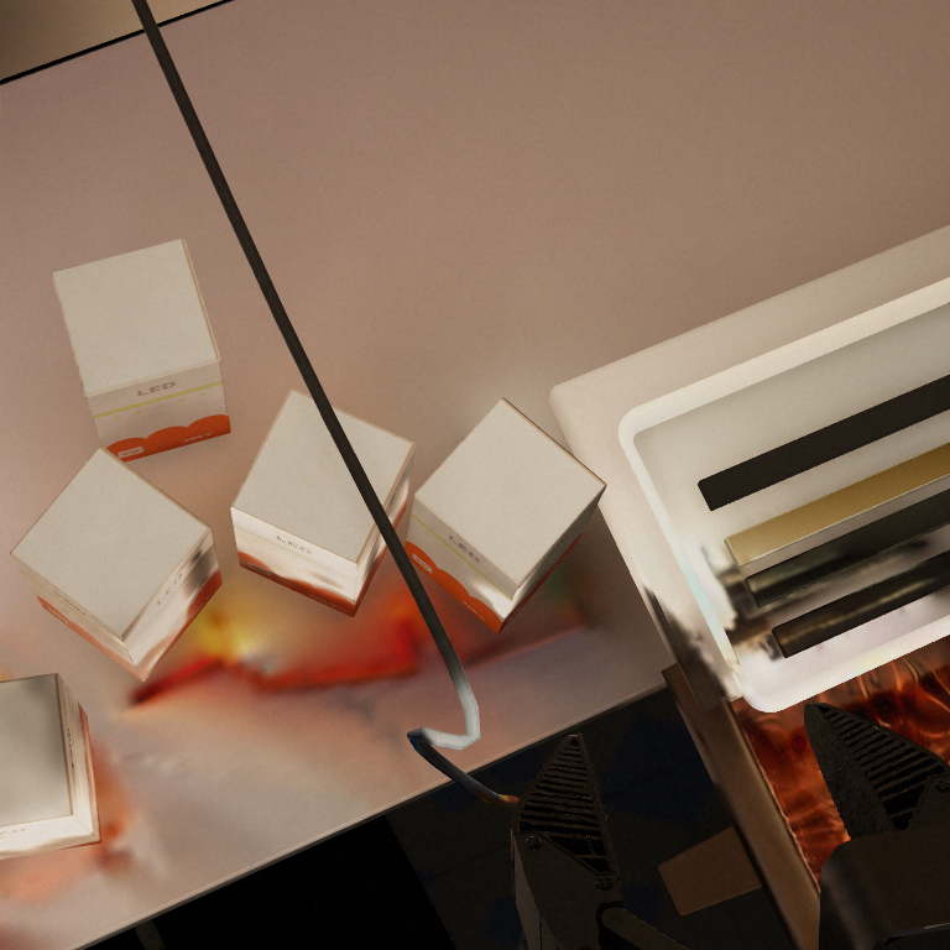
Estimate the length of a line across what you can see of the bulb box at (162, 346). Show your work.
Physical size ≈ 4.9 cm
Endpoints: (78, 370), (212, 332)
Size in pixels = sqrt((212 - 78)^2 + (370 - 332)^2) = 139 px
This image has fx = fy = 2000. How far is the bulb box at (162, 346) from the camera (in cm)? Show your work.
Distance from the camera = focal length * physical size / size in pixels = 2000 * 4.9 / 139 = 70.5 cm
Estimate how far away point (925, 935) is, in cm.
36.8
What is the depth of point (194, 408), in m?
0.747
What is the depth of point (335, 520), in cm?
69.3
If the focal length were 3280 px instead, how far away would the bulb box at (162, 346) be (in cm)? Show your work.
Distance from the camera = focal length * physical size / size in pixels = 3280 * 4.9 / 139 = 115.6 cm
